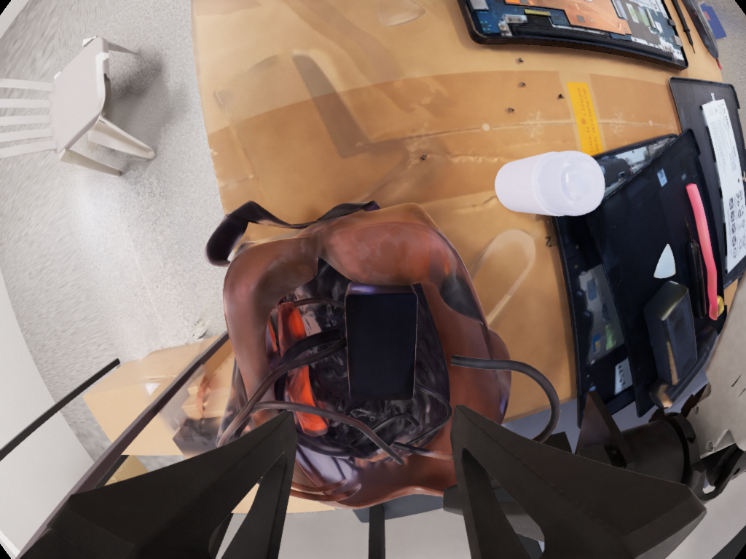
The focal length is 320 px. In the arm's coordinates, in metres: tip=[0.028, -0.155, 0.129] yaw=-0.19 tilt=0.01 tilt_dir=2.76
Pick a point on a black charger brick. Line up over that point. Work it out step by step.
Black charger brick: pixel (391, 349)
Going straight down, the gripper lands at: (374, 347)
Offset right in the picture ~ 0.008 m
Offset up in the picture ~ 0.000 m
Picture right, in the arm's axes = (cos(yaw), sin(yaw)) = (cos(-0.19), sin(-0.19)) = (0.982, -0.189)
Picture up, in the arm's axes = (-sin(yaw), cos(yaw)) = (0.189, 0.982)
Move = offset right * picture right + offset up * picture up = 0.008 * (0.982, -0.189) + 0.000 * (0.189, 0.982) = (0.008, -0.002) m
New position = tip + move = (0.028, -0.155) + (0.008, -0.002) = (0.036, -0.157) m
Length of the move = sqrt(0.008**2 + (-0.002)**2) = 0.008 m
Lined up already (within 0.02 m)? 0.008 < 0.02, so yes
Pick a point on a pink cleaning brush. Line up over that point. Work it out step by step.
Pink cleaning brush: pixel (716, 304)
Going straight down, the gripper lands at: (374, 347)
Offset right in the picture ~ 0.417 m
Offset up in the picture ~ -0.013 m, ignoring height (the point only appears above the landing spot because of the viewpoint)
Picture right, in the arm's axes = (cos(yaw), sin(yaw)) = (cos(-0.19), sin(-0.19)) = (0.982, -0.189)
Picture up, in the arm's axes = (-sin(yaw), cos(yaw)) = (0.189, 0.982)
Move = offset right * picture right + offset up * picture up = 0.417 * (0.982, -0.189) + (-0.013) * (0.189, 0.982) = (0.407, -0.092) m
New position = tip + move = (0.028, -0.155) + (0.407, -0.092) = (0.435, -0.247) m
Length of the move = sqrt(0.407**2 + (-0.092)**2) = 0.417 m
Lined up already (within 0.02 m)? 0.417 >= 0.02, so no
